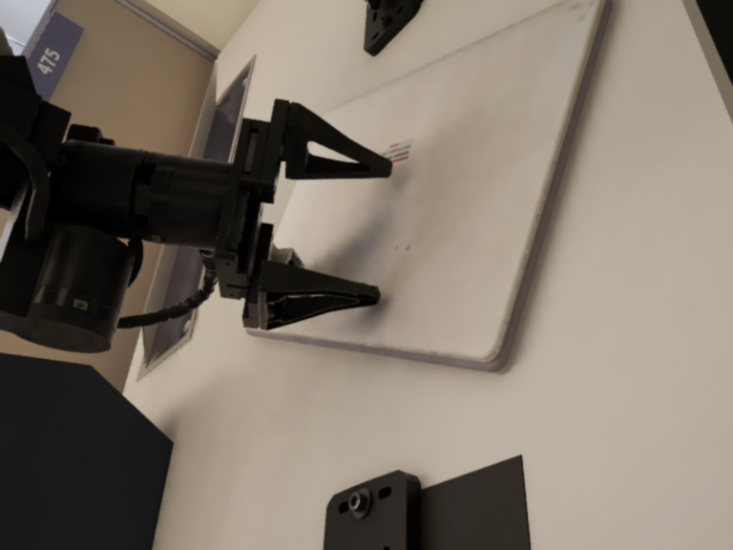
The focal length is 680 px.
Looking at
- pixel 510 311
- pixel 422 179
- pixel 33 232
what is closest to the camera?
pixel 510 311

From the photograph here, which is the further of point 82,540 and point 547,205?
point 82,540

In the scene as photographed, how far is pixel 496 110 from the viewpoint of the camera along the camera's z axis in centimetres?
41.4

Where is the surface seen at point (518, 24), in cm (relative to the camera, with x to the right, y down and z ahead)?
(9.7, -16.0, 43.6)

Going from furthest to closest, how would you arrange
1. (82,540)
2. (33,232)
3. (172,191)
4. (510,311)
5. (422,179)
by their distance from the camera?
(82,540), (422,179), (172,191), (33,232), (510,311)

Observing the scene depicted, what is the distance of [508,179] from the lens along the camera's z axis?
37.5cm

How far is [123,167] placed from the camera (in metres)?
0.406

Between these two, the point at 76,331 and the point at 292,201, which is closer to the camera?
the point at 76,331

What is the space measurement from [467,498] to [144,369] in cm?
57.6

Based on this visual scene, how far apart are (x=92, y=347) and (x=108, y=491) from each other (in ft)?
0.782

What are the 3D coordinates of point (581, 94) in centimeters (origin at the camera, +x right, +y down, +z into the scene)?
(11.6, -9.8, 36.9)

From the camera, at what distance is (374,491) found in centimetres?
36.2

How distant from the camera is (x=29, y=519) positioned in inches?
20.99

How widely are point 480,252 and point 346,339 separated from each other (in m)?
0.118

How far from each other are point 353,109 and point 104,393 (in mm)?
342

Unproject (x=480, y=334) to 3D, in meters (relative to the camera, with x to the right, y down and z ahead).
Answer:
(0.057, 0.030, 0.340)

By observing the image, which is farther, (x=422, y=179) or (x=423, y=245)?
(x=422, y=179)

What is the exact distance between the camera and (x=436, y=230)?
411 mm

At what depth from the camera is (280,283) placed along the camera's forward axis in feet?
1.267

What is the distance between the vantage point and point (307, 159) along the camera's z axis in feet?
1.576

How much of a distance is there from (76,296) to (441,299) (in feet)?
0.656

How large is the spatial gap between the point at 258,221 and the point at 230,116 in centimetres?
74.9

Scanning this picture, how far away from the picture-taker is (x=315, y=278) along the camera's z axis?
0.398 m
